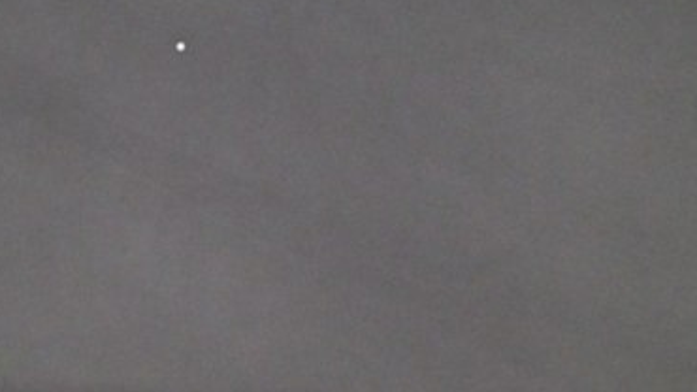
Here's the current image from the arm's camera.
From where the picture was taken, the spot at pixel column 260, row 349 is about 32.6 centimetres away.
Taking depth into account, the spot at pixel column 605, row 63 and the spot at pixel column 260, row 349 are 11.8 centimetres apart.
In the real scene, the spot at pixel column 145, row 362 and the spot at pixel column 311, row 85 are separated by 8.4 centimetres, point to point.
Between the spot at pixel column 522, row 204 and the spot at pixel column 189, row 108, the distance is 8.4 centimetres.
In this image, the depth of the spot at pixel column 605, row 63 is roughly 37.3 centimetres.
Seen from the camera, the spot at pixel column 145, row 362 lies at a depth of 32.1 centimetres.
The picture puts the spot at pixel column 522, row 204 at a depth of 35.0 centimetres.
